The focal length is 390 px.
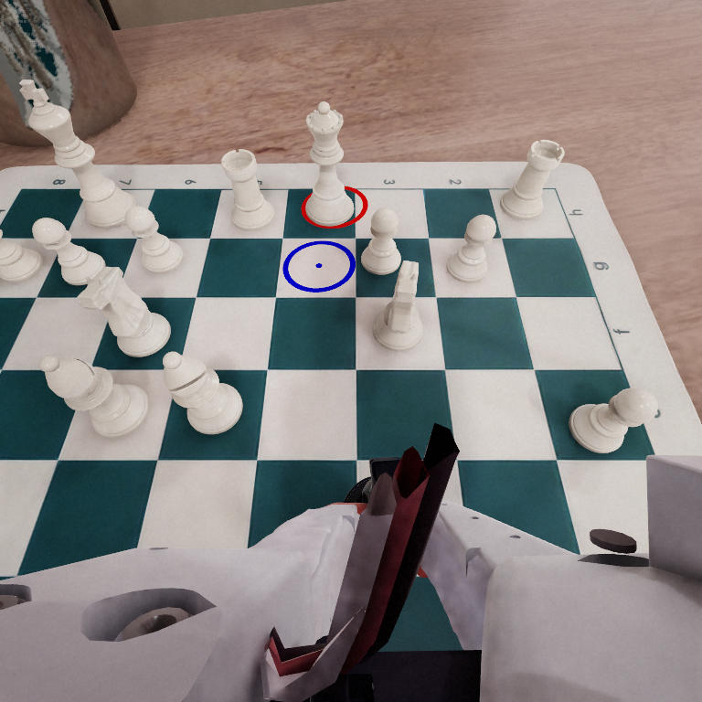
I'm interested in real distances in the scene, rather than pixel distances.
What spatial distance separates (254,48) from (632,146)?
0.28 m

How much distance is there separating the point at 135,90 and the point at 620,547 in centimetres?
35.7

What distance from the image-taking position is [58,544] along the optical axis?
0.442ft

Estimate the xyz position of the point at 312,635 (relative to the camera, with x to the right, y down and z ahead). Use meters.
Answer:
(-0.004, 0.032, 0.043)

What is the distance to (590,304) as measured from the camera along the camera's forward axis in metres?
0.18

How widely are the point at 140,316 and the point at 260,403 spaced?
6.2 cm

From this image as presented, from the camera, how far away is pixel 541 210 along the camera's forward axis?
211mm

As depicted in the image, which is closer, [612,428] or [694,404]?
[612,428]

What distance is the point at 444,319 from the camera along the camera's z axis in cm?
18.0

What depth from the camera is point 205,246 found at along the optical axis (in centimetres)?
20.2

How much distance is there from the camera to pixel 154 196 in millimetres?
220

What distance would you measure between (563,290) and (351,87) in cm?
21.1

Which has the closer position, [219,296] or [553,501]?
[553,501]

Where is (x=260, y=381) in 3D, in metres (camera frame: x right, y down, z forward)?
(-0.039, 0.013, 0.164)

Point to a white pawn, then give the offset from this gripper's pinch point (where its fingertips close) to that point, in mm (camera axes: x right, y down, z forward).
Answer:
(388, 259), offset (18, -84, 92)

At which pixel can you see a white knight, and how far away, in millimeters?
(135,335), 161 millimeters

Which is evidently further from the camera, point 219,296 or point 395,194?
point 395,194

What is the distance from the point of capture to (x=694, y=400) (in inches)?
6.43

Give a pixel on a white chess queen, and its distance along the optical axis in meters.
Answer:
(325, 204), 0.201 meters

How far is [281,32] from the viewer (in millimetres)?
319
